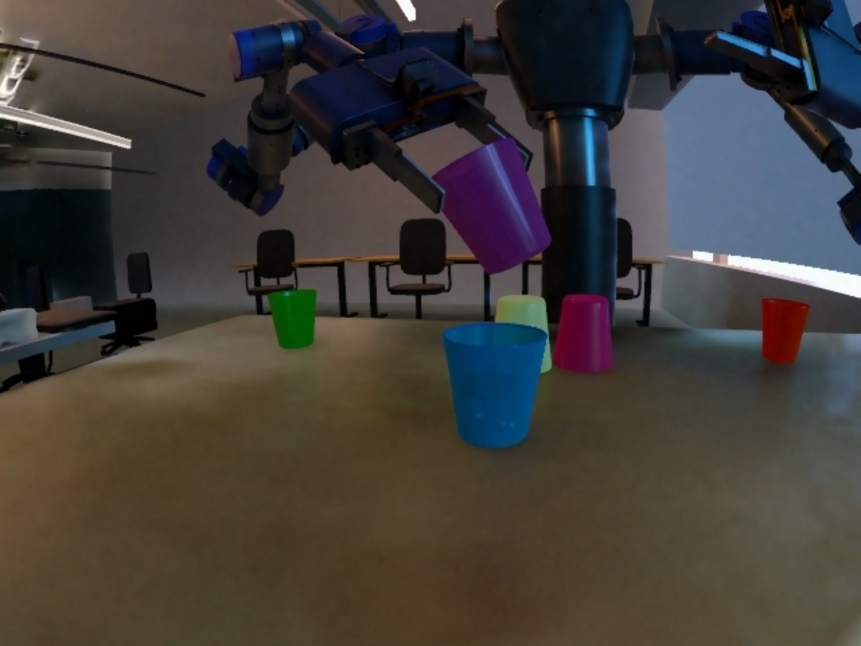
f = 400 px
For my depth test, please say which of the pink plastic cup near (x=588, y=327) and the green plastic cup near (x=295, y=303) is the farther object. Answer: The green plastic cup.
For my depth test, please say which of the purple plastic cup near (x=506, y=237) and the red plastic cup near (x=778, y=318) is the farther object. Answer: The red plastic cup.
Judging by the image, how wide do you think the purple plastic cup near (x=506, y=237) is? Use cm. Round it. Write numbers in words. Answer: Six centimetres.
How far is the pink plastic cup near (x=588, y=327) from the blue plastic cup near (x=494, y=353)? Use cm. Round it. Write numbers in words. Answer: Twenty-three centimetres.
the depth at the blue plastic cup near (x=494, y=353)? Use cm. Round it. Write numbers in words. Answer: Twenty-six centimetres.
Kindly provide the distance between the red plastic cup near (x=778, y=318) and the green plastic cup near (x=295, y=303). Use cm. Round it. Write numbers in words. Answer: Seventy centimetres.
